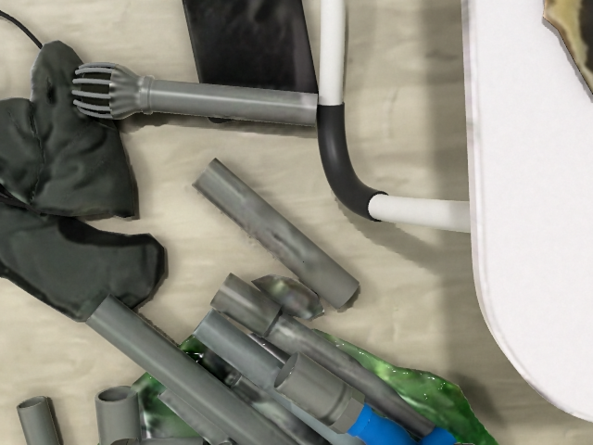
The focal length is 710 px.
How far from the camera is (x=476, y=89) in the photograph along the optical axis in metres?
0.228

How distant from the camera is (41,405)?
50.6 centimetres

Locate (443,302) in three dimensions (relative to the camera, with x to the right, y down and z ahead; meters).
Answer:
(0.104, 0.057, 0.503)

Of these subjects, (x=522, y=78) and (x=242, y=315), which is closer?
(x=522, y=78)

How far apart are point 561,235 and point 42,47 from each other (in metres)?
0.366

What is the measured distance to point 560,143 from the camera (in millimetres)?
231

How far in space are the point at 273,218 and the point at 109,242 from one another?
114mm

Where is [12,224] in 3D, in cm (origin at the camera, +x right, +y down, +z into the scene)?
(-19.7, 0.2, 49.2)

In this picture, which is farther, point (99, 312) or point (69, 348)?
point (69, 348)

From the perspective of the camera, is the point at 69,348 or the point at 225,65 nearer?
the point at 225,65

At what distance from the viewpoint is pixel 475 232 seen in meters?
0.239

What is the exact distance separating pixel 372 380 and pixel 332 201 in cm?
12.7

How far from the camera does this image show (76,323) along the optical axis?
0.512m

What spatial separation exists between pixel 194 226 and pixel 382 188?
0.134 m

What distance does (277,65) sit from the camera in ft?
1.538

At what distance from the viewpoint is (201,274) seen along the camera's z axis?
504 mm

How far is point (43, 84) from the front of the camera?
18.03 inches

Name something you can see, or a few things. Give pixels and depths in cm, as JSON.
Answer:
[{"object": "grey curved fragment", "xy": [307, 304], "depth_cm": 48.8}, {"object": "blue plastic tap", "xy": [344, 402], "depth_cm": 46.7}, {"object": "grey strainer fitting", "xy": [148, 95], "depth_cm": 45.3}, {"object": "long grey pipe", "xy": [175, 370], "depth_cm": 47.6}, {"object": "grey pipe offcut", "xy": [267, 311], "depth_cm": 47.4}, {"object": "green plastic bag", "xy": [425, 390], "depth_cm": 48.7}]
